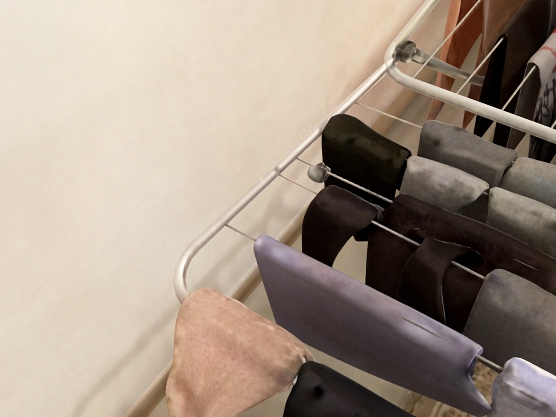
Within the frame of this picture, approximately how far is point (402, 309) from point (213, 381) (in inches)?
7.21

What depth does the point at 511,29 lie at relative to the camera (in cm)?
85.3

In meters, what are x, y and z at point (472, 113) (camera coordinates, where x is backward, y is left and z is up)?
(-1.241, -0.375, 0.182)

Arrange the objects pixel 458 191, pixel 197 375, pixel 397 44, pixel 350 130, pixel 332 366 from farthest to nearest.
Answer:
pixel 332 366
pixel 397 44
pixel 350 130
pixel 458 191
pixel 197 375

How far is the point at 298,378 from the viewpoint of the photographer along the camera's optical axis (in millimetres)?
552

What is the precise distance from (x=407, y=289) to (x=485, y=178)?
163 mm

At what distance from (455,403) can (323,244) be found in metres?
0.217

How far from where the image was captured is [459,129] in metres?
0.738

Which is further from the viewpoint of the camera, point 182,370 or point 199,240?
point 199,240

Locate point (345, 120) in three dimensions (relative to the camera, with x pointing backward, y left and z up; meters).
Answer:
(-0.759, -0.079, 0.103)

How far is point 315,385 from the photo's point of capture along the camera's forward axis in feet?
1.774

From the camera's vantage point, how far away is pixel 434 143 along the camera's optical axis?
2.474ft

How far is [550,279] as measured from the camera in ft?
1.987

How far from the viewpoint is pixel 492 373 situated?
4.339 ft

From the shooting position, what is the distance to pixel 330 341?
713 millimetres

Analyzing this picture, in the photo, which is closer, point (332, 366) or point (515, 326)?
point (515, 326)

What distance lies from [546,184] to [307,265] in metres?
0.275
